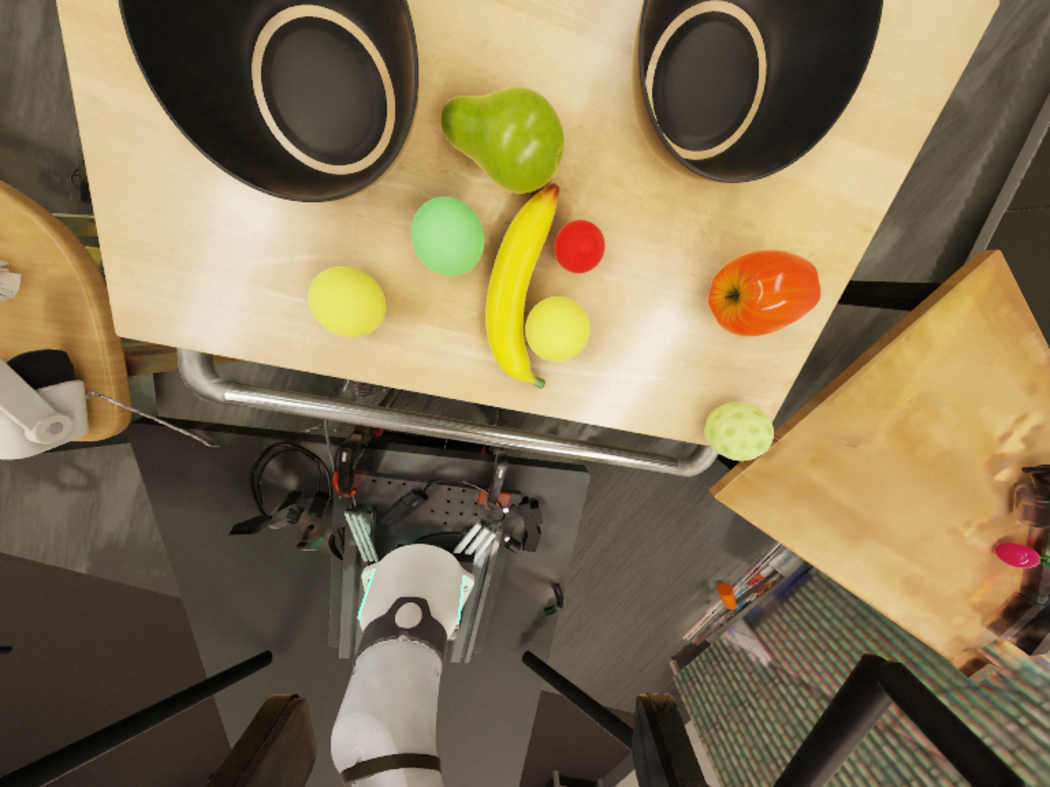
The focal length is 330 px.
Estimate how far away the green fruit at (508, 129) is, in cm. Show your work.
Real span: about 8.3 cm
Opposite edges: (469, 95), (556, 172)
Span in pixels = sqrt((556 - 469)^2 + (172 - 95)^2) = 116 px
Depth = focal length * real span / span in pixels = 330 * 8.3 / 116 = 23.6 cm
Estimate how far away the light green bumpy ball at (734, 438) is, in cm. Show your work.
Real span: about 6.2 cm
Opposite edges: (726, 457), (751, 405)
Span in pixels = sqrt((751 - 726)^2 + (457 - 405)^2) = 58 px
Depth = focal length * real span / span in pixels = 330 * 6.2 / 58 = 35.3 cm
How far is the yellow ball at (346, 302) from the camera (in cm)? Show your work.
Real span: about 5.8 cm
Opposite edges: (346, 266), (346, 337)
Span in pixels = 337 - 266 = 71 px
Depth = focal length * real span / span in pixels = 330 * 5.8 / 71 = 27.0 cm
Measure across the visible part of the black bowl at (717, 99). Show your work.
Real span: about 16.6 cm
Opposite edges: (631, 91), (855, 91)
Span in pixels = 855 - 631 = 224 px
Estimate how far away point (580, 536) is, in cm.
159.6
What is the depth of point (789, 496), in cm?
64.0
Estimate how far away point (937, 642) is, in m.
0.88
